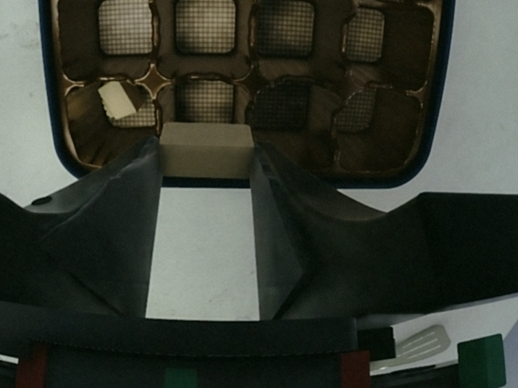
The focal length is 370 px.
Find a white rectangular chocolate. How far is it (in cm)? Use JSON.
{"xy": [183, 142], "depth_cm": 14.0}
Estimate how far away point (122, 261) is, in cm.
9.4
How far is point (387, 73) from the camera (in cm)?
18.1
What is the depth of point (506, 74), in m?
0.197
